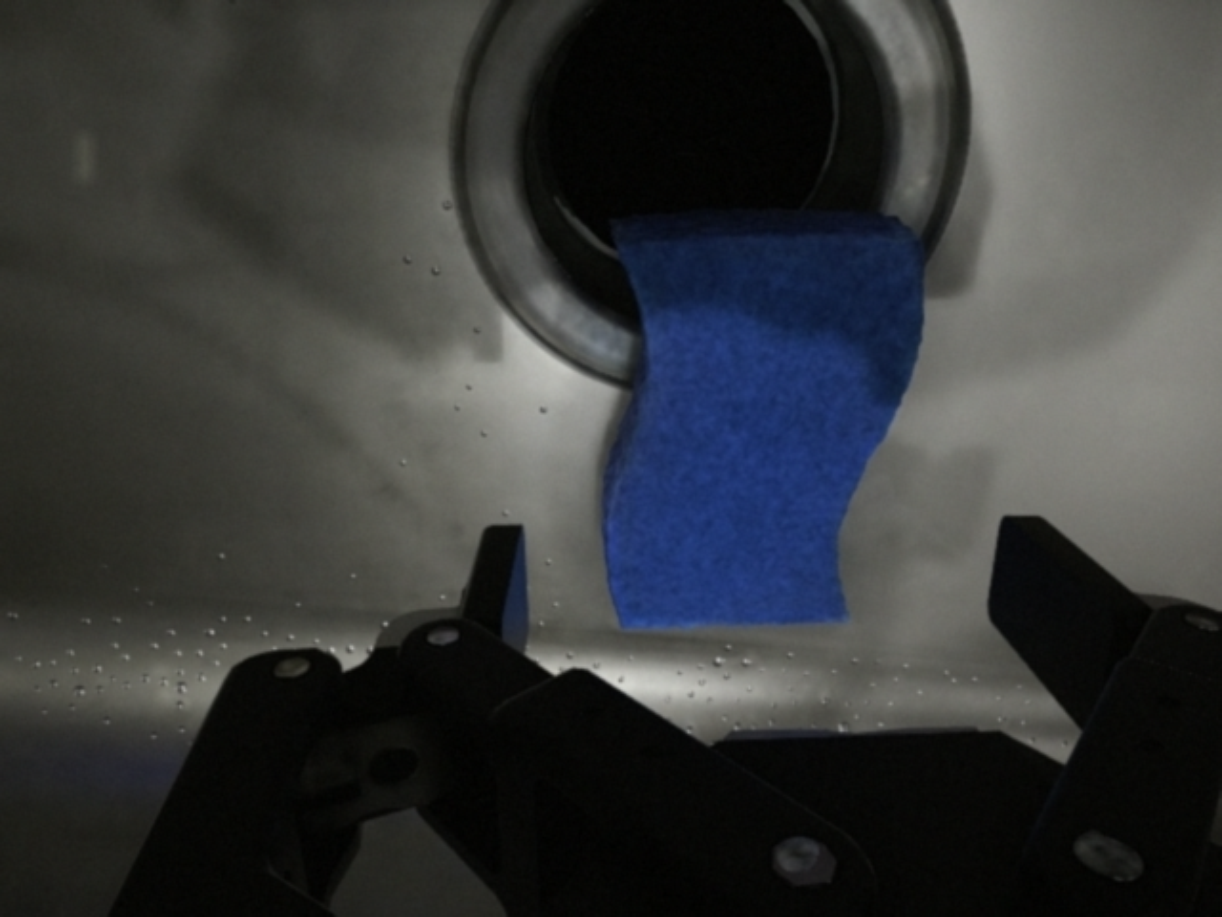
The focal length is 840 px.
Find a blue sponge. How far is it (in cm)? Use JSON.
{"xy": [695, 476], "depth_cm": 21.7}
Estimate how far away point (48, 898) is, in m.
0.23
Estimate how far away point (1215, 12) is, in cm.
17.9
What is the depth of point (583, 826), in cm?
9.7
